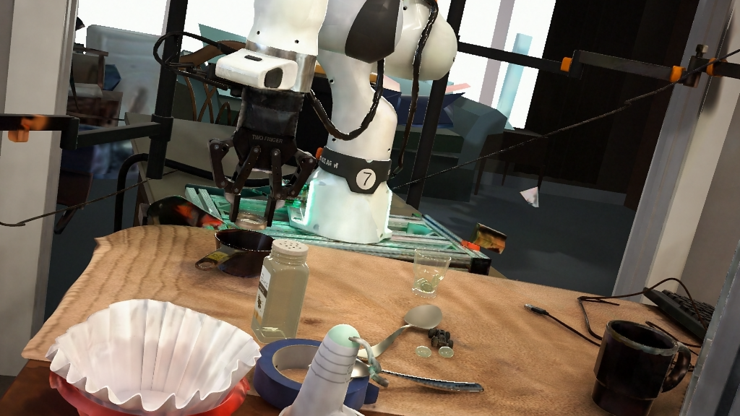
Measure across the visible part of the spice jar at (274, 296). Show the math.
True size ~ 5.1 cm
Edges: (257, 293), (303, 302)
Apparent size = sqrt((303 - 257)**2 + (302 - 293)**2) = 47 px
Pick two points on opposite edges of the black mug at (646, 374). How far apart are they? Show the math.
True size ~ 9.6 cm
Edges: (596, 360), (678, 384)
Apparent size = sqrt((678 - 596)**2 + (384 - 360)**2) = 85 px
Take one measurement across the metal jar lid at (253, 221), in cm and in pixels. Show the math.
True size ~ 3.9 cm
Edges: (236, 219), (266, 224)
Apparent size = sqrt((266 - 236)**2 + (224 - 219)**2) = 30 px
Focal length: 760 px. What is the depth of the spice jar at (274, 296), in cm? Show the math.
Distance = focal length * true size / apparent size = 760 * 5.1 / 47 = 82.5 cm
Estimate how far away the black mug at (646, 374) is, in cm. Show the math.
Distance = focal length * true size / apparent size = 760 * 9.6 / 85 = 85.8 cm
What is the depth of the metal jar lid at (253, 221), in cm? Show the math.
Distance = focal length * true size / apparent size = 760 * 3.9 / 30 = 98.8 cm
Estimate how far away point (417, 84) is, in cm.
122.0
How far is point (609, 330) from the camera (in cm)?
80.5
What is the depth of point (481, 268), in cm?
134.0
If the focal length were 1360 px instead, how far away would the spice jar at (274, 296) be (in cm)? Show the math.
Distance = focal length * true size / apparent size = 1360 * 5.1 / 47 = 147.6 cm
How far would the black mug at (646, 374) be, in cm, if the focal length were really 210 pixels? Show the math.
Distance = focal length * true size / apparent size = 210 * 9.6 / 85 = 23.7 cm
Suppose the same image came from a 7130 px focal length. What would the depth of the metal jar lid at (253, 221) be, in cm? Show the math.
Distance = focal length * true size / apparent size = 7130 * 3.9 / 30 = 926.9 cm
